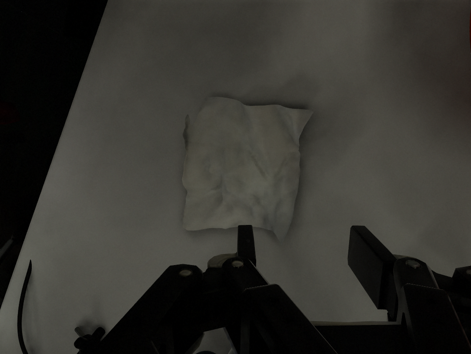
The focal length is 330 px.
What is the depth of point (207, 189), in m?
0.290
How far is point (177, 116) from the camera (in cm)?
29.2
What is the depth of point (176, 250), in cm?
32.1
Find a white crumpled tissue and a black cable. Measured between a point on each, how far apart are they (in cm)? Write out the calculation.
White crumpled tissue: at (244, 176), depth ≈ 26.7 cm
Black cable: at (21, 343), depth ≈ 44.6 cm
Offset across the image ≈ 37.3 cm
Depth offset = 44.6 - 26.7 = 17.9 cm
Straight-line distance = √(offset across the image² + depth offset²) = √(37.3² + 17.9²) = 41.4 cm
